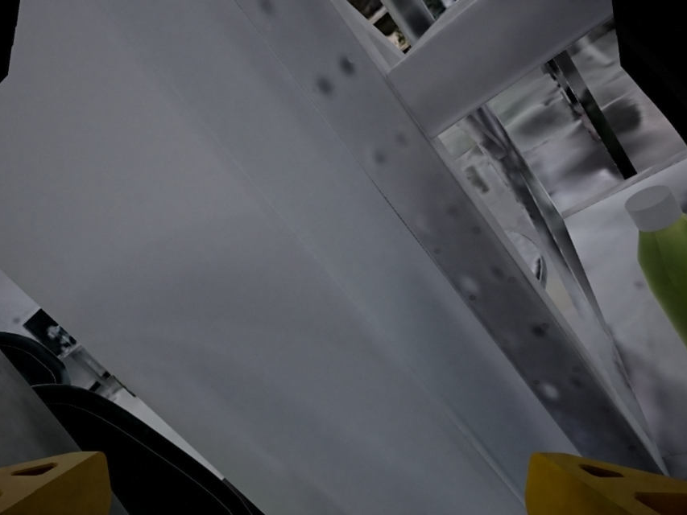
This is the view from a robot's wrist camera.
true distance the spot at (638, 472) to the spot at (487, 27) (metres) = 0.259
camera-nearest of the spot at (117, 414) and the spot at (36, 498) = spot at (36, 498)
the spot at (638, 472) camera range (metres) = 0.081
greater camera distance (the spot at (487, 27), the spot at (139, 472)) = spot at (139, 472)
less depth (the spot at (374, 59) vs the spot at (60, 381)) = spot at (374, 59)
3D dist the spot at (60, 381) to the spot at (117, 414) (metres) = 0.130
